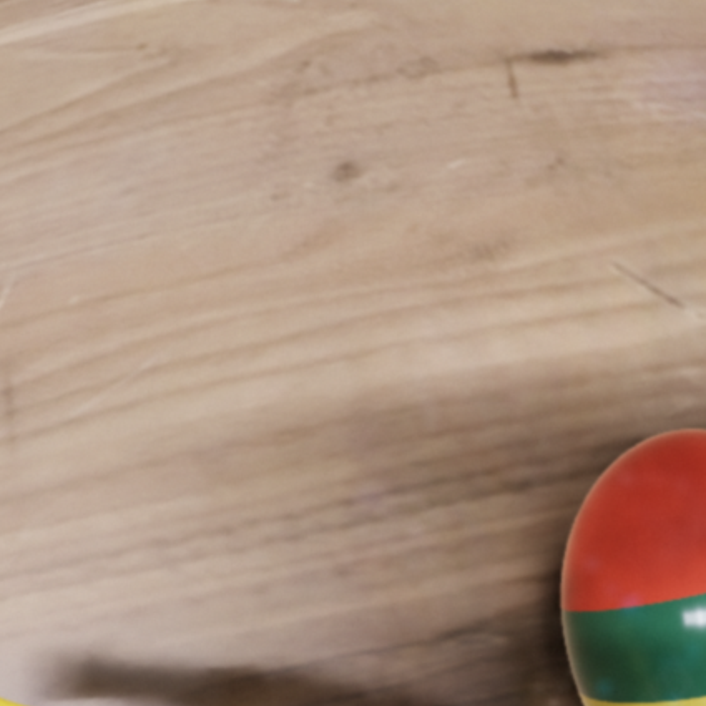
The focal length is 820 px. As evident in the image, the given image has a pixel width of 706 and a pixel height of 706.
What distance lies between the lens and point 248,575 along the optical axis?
0.560 feet

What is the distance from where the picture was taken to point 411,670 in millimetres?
166

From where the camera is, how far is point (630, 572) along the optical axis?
0.129 metres

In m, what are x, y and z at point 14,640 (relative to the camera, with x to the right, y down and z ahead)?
(-0.076, 0.062, 0.163)

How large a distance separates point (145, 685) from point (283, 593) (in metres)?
0.036

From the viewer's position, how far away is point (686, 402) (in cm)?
19.0

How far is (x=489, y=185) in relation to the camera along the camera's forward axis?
20.6 centimetres

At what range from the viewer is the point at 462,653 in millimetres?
167

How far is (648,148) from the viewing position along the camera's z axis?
0.214 meters

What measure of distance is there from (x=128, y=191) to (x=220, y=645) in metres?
0.113

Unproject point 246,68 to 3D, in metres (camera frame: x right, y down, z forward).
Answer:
(-0.027, -0.078, 0.215)

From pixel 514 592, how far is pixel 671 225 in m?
0.105

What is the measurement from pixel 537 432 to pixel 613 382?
0.078 ft

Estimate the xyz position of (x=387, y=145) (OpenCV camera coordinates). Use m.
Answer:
(0.009, -0.054, 0.208)

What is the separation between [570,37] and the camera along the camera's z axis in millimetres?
226

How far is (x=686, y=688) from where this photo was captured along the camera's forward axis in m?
0.120
